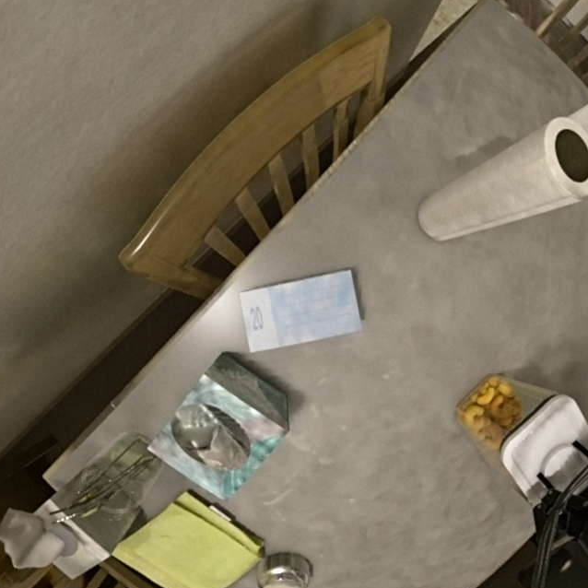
Q: In this picture, how far from the camera is the clear storage container @ (x=486, y=428) in m? Round it.
A: 0.41 meters
Q: Tell me the distance from the viewpoint to the teal tissue box @ (x=215, y=418). (Unit: m) Round it.
A: 0.37 meters
Q: Not the pixel distance, the real one: how far is the white paper towel roll @ (x=540, y=182) from the teal tissue box @ (x=215, y=418) in m? Round it.
A: 0.36 meters
